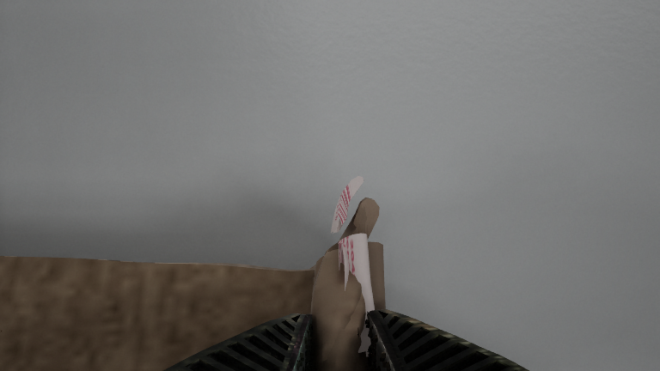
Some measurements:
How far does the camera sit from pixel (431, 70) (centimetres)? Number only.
24

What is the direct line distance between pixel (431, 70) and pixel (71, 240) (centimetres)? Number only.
12

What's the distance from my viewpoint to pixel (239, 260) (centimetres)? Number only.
22

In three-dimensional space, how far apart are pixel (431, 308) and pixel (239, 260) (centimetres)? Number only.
6

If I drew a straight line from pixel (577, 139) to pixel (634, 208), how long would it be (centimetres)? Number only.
3

